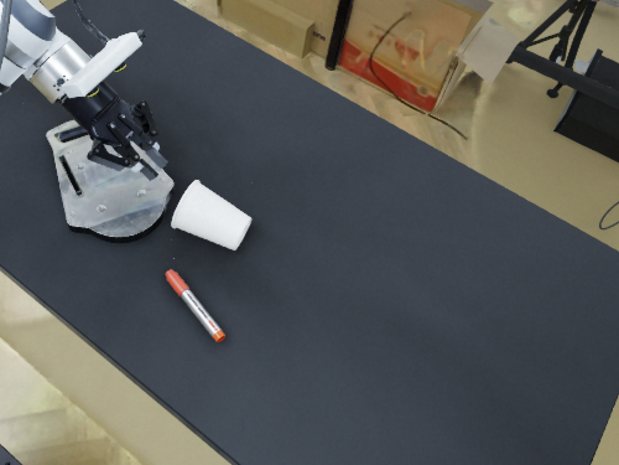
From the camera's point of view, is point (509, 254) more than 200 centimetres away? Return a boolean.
False
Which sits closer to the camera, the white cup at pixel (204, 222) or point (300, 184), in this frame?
The white cup at pixel (204, 222)
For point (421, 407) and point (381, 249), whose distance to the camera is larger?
Point (381, 249)
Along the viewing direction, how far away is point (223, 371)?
86.4 centimetres
